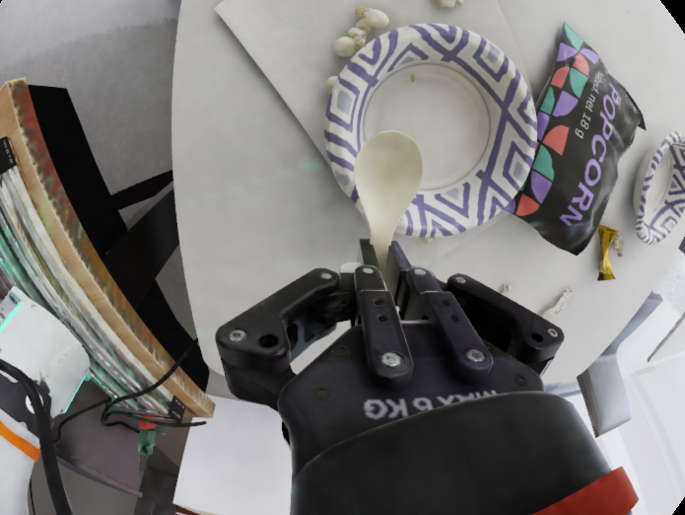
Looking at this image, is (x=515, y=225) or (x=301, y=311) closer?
(x=301, y=311)

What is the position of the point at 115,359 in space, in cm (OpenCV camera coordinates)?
(-31.2, 13.9, 29.8)

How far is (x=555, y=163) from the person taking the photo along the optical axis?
0.555 feet

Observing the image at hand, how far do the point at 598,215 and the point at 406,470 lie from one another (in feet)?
0.886

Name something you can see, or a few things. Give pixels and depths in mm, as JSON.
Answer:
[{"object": "white blue patterned bowl", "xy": [649, 199], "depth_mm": 225}, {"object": "yellow wrapper", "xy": [604, 236], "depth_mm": 246}, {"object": "black popcorn snack bag", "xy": [578, 179], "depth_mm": 167}, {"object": "cream spoon", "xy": [388, 159], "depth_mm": 146}]

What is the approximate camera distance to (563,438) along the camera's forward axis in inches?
1.21

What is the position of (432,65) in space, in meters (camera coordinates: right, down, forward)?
(0.063, -0.133, 0.166)

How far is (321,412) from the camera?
0.207 feet

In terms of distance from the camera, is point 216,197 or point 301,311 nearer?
point 301,311

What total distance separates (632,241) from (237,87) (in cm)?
49.8

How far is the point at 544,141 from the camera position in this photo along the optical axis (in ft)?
0.546

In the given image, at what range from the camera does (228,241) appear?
0.247m

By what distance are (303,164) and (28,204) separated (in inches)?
12.67

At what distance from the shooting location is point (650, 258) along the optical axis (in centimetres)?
28.5

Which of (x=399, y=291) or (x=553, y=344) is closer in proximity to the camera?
(x=553, y=344)

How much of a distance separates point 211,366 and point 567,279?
0.492m

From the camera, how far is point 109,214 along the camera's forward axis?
343 millimetres

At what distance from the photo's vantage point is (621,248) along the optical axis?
0.251 meters
